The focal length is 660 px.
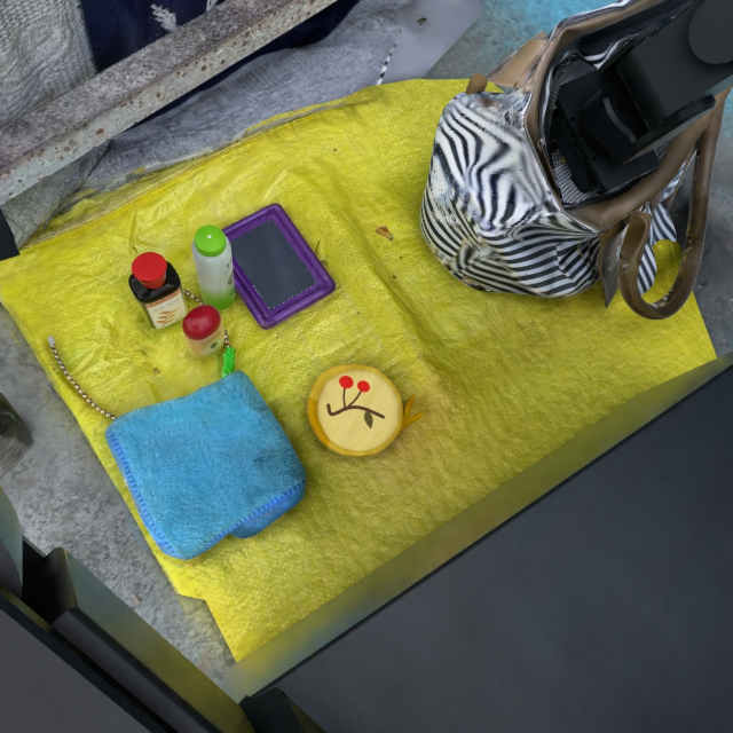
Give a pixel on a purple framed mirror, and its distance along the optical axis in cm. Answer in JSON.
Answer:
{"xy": [274, 293], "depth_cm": 67.8}

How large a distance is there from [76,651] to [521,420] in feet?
1.858

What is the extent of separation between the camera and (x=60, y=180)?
2.141ft

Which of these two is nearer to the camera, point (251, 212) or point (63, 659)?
point (63, 659)

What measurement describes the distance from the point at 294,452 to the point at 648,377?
400 mm

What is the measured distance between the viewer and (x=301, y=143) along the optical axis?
73.7cm

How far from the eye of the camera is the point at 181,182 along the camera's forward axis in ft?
2.318

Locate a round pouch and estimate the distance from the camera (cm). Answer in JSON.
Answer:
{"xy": [365, 399], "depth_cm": 65.0}

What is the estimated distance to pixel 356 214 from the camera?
0.731 m

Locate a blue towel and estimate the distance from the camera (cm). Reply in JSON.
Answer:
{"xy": [219, 466], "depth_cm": 59.2}

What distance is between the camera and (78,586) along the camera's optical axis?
20.1 centimetres

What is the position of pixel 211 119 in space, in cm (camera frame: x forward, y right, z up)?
(72.0, -16.9, 26.9)

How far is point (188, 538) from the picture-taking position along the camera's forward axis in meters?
0.571

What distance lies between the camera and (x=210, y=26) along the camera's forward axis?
59.2 centimetres

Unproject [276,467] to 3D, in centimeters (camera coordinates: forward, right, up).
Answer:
(60.6, -8.3, -9.3)

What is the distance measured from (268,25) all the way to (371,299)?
0.278 metres

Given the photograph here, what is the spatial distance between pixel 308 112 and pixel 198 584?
51.2 cm

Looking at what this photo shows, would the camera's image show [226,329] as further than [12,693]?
Yes

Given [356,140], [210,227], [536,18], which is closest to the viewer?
[210,227]

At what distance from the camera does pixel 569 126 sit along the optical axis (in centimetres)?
57.9

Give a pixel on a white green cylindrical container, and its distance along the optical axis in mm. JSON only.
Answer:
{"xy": [218, 269], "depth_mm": 580}

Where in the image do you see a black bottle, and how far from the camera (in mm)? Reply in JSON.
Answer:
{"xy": [174, 308], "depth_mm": 627}
